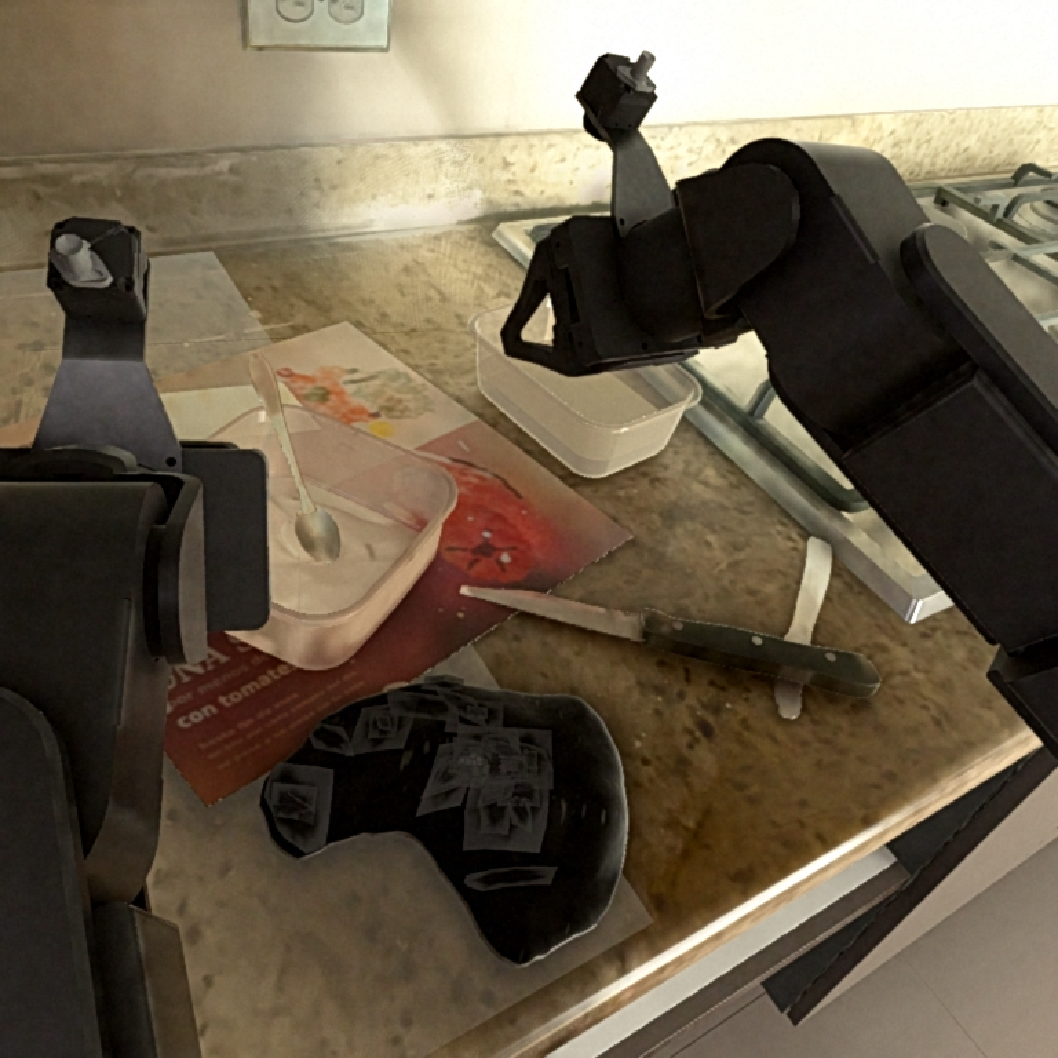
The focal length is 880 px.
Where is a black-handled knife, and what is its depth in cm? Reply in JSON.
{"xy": [852, 682], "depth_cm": 46.5}
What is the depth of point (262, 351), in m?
0.629
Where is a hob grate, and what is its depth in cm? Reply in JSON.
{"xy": [1000, 204], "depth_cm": 100.0}
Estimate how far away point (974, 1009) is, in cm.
129.8
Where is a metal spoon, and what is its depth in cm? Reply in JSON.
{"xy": [313, 540], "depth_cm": 49.0}
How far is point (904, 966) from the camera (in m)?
1.329
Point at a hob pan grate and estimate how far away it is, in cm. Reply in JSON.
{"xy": [784, 449], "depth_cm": 60.4}
